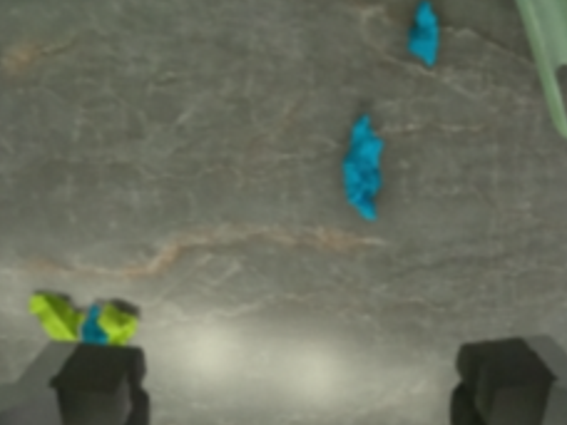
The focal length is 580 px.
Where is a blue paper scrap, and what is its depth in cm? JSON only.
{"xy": [369, 182], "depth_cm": 24.2}
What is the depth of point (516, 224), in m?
0.252
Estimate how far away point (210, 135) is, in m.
0.250
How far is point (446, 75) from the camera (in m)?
0.245
